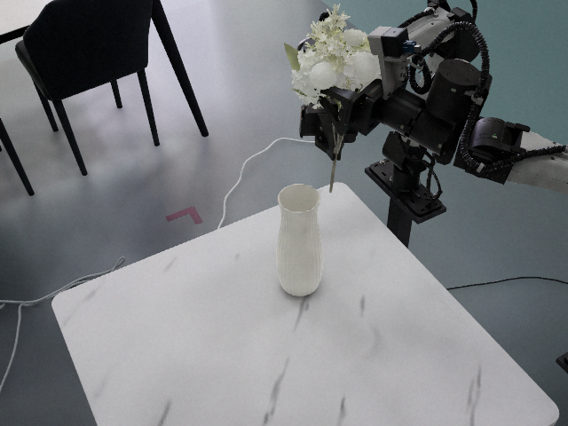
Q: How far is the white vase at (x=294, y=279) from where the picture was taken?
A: 1.28 m
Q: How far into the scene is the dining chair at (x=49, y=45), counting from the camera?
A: 2.19 m
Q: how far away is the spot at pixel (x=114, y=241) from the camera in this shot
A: 2.47 m
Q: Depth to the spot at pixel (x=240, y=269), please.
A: 1.39 m
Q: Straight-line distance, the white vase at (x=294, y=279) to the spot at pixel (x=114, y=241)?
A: 1.35 m
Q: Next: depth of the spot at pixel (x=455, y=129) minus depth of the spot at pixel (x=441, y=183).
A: -1.76 m
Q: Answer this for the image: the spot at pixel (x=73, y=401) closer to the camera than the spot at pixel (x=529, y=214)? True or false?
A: True
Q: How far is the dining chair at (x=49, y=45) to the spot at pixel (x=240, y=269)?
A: 1.26 m
